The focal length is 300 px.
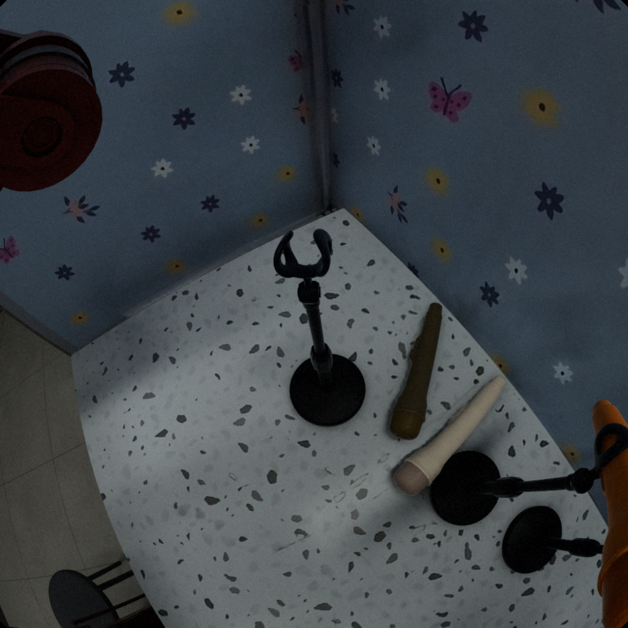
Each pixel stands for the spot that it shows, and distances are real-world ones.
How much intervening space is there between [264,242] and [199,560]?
0.660m

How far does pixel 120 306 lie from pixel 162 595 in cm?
58.3

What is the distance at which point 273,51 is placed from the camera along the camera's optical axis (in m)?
0.361

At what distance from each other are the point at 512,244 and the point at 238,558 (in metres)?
0.565

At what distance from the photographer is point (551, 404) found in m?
0.354

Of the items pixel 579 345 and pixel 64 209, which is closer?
pixel 579 345

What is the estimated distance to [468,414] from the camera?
14.89 inches

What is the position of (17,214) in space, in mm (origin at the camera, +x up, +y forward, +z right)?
(159, 300, -476)

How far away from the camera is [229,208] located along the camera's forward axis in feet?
1.906

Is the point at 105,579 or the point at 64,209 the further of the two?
the point at 105,579

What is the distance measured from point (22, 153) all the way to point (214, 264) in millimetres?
613

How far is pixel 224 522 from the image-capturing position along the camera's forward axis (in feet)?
1.153

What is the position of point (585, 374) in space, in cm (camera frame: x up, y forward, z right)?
(-7.9, 27.8, 35.6)

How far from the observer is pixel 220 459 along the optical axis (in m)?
0.402

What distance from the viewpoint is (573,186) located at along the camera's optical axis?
0.681 feet

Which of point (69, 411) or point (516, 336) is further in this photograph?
point (69, 411)

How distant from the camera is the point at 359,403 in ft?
1.378
